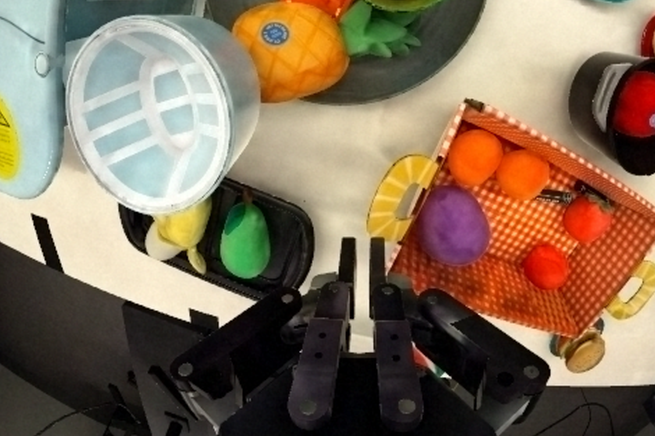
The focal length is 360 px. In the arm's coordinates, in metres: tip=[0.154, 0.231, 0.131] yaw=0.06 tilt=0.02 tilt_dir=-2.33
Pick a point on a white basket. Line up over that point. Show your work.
White basket: pixel (166, 135)
Going straight down, the gripper lands at: (371, 139)
Gap right in the picture ≈ -0.132 m
Gap up in the picture ≈ 0.053 m
Picture right, in the arm's axes = (cos(yaw), sin(yaw)) = (cos(0.06), sin(0.06)) = (0.998, 0.060)
Picture up, in the arm's axes = (-sin(yaw), cos(yaw)) = (-0.060, 0.998)
Move = gap right · picture right + gap up · picture up = -0.132 · (0.998, 0.060) + 0.053 · (-0.060, 0.998) = (-0.135, 0.045) m
New position = tip + move = (0.154, 0.231) + (-0.135, 0.045) = (0.019, 0.276) m
Length of the move = √((-0.135)² + 0.045²) = 0.142 m
Already lined up (within 0.02 m)? 0.142 ≥ 0.02, so no
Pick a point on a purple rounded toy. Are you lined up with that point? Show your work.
Purple rounded toy: pixel (459, 216)
Going straight down, the gripper lands at: (371, 139)
Gap right in the picture ≈ 0.081 m
Gap up in the picture ≈ -0.051 m
Picture right, in the arm's axes = (cos(yaw), sin(yaw)) = (cos(0.06), sin(0.06)) = (0.998, 0.060)
Picture up, in the arm's axes = (-sin(yaw), cos(yaw)) = (-0.060, 0.998)
Move = gap right · picture right + gap up · picture up = 0.081 · (0.998, 0.060) + (-0.051) · (-0.060, 0.998) = (0.084, -0.046) m
New position = tip + move = (0.154, 0.231) + (0.084, -0.046) = (0.238, 0.185) m
Length of the move = √(0.084² + (-0.046)²) = 0.096 m
Lined up (within 0.02 m)? 0.096 ≥ 0.02, so no
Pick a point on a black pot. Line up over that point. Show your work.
Black pot: pixel (636, 160)
Going straight down, the gripper lands at: (371, 139)
Gap right in the picture ≈ 0.274 m
Gap up in the picture ≈ 0.011 m (measured in the arm's xy plane; from this camera angle, the point appears below the landing spot)
Picture right, in the arm's axes = (cos(yaw), sin(yaw)) = (cos(0.06), sin(0.06)) = (0.998, 0.060)
Picture up, in the arm's axes = (-sin(yaw), cos(yaw)) = (-0.060, 0.998)
Move = gap right · picture right + gap up · picture up = 0.274 · (0.998, 0.060) + 0.011 · (-0.060, 0.998) = (0.273, 0.027) m
New position = tip + move = (0.154, 0.231) + (0.273, 0.027) = (0.427, 0.258) m
Length of the move = √(0.273² + 0.027²) = 0.274 m
Already lined up (within 0.02 m)? 0.274 ≥ 0.02, so no
